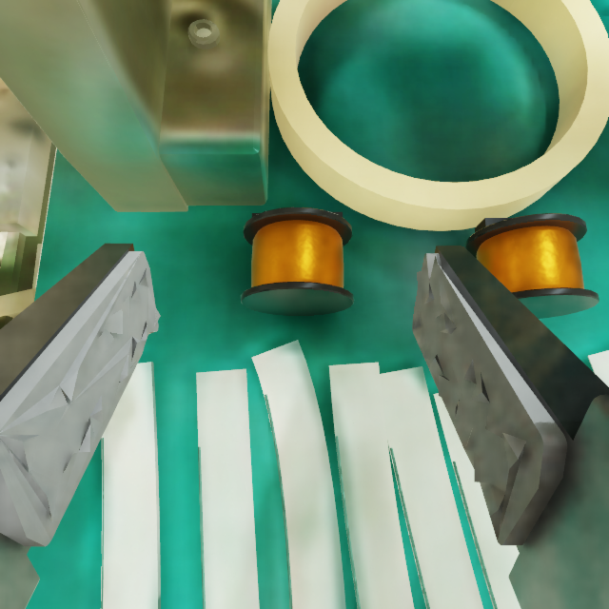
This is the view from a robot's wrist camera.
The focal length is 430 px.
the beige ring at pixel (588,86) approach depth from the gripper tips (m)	0.075
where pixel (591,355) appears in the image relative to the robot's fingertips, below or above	below
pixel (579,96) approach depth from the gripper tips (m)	0.077
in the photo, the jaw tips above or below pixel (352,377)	above
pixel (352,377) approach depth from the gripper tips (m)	0.026
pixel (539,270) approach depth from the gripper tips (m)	0.026
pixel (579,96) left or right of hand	right
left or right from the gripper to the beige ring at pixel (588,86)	right
